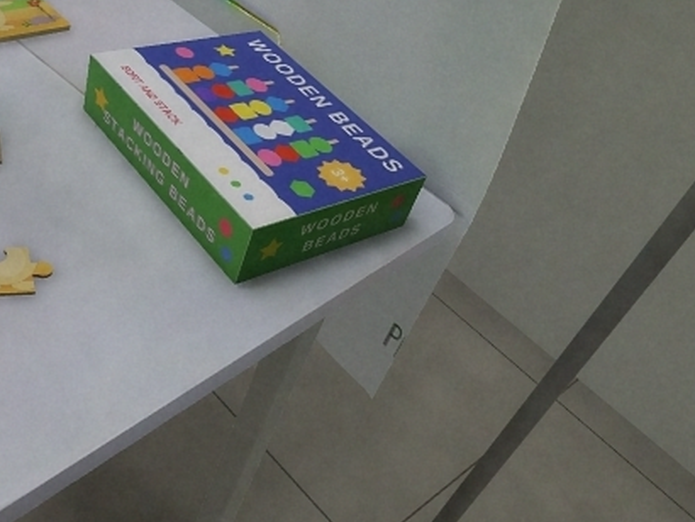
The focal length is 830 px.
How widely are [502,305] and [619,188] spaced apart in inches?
14.91

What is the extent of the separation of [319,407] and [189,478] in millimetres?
297

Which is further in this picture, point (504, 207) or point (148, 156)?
point (504, 207)

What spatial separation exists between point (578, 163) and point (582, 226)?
0.406ft

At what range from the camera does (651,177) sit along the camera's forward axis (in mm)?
1561

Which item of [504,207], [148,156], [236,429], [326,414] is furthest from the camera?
[504,207]

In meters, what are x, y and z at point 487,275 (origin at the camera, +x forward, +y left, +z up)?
(1.861, -0.298, -0.032)

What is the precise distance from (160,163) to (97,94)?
9.6cm

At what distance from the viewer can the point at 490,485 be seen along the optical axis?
1.506m

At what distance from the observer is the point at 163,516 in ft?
4.069

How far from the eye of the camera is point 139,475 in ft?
4.188

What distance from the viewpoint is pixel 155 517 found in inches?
48.55

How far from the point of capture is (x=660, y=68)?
1493 millimetres

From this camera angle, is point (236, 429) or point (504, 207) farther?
point (504, 207)

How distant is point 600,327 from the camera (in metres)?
0.754

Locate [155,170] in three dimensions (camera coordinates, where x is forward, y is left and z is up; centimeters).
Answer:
(62.0, 14.7, 6.9)

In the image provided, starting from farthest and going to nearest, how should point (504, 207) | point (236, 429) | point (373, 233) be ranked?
point (504, 207) → point (236, 429) → point (373, 233)

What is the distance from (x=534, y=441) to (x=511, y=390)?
0.120 m

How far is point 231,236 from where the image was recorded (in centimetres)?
57.0

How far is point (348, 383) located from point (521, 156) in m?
0.573

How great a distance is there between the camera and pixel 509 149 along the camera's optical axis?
1.728 meters

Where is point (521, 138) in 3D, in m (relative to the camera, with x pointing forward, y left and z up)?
(1.702, -0.336, 0.241)
